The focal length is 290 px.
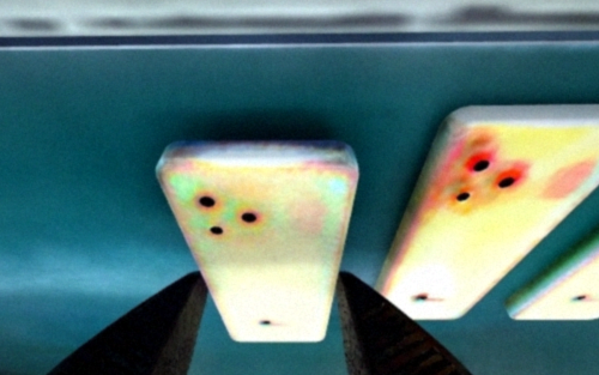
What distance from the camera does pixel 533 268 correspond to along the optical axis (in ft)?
0.436

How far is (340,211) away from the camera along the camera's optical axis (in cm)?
7.7

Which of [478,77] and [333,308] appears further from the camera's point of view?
[333,308]

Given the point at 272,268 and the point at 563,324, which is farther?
the point at 563,324

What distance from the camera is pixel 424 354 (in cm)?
7.6

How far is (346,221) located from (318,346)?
0.170 metres

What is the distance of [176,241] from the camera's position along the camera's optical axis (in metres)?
0.116

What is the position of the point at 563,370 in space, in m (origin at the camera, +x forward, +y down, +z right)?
(0.259, 0.168, 0.241)

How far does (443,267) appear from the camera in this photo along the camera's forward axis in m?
0.116

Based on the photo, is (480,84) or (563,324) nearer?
(480,84)

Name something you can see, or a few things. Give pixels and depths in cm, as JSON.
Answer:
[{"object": "cream phone back cover", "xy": [272, 200], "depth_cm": 7.4}]

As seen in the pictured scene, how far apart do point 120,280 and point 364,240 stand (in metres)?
0.120

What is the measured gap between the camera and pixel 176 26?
6.2 cm

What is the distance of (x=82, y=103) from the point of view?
0.242 feet

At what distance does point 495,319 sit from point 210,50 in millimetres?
209

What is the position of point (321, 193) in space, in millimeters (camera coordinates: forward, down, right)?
(72, 2, 5)

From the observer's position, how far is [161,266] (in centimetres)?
12.9

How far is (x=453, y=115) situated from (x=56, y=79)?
0.099 m
